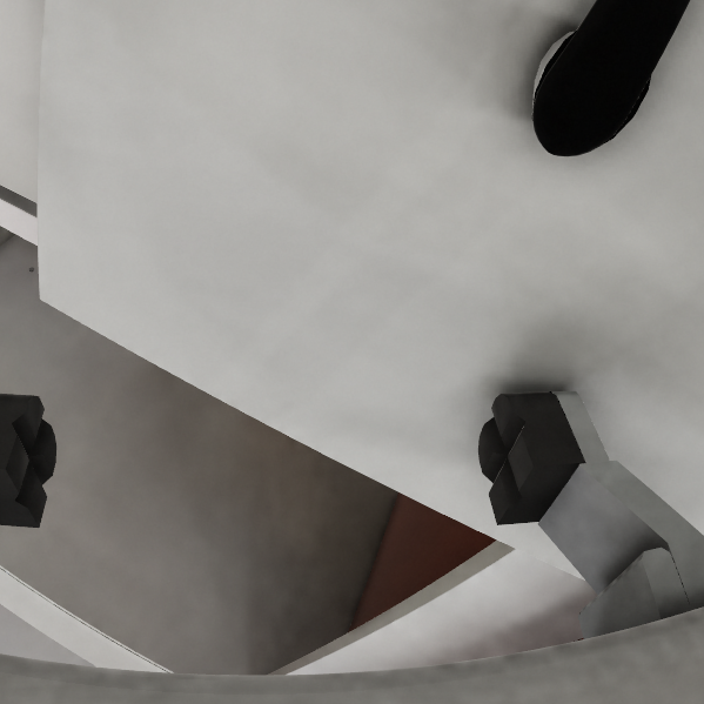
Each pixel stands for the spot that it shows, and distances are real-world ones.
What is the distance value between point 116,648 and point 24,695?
620 mm

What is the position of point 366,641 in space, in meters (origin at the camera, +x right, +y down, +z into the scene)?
(0.014, 0.178, 0.324)

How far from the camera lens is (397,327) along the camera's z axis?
10.3cm

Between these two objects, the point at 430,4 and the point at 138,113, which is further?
the point at 138,113

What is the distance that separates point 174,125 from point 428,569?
0.496 meters

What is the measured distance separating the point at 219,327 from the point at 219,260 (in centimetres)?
1.7

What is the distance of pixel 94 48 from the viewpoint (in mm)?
81

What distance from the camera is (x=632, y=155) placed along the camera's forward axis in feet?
0.231

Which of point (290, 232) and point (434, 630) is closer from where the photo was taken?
point (290, 232)

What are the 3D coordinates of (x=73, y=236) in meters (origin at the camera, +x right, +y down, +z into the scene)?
(-0.060, -0.025, 0.112)

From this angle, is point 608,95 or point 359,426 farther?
point 359,426

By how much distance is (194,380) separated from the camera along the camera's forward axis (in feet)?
0.428

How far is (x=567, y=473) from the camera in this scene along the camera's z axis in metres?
0.086

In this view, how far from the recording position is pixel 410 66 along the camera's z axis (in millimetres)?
72

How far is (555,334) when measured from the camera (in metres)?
0.093

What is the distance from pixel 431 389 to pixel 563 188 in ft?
0.155

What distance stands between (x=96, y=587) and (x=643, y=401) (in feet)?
1.981

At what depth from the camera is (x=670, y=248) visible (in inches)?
3.03

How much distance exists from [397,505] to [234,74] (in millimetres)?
709

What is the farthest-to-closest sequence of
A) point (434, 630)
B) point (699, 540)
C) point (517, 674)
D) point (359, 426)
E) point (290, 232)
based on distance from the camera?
point (434, 630)
point (359, 426)
point (290, 232)
point (699, 540)
point (517, 674)

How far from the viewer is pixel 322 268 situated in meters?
0.099

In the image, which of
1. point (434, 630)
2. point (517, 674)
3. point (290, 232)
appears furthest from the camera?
point (434, 630)

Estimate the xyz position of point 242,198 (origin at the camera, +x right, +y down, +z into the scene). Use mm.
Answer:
(-18, -26, 94)
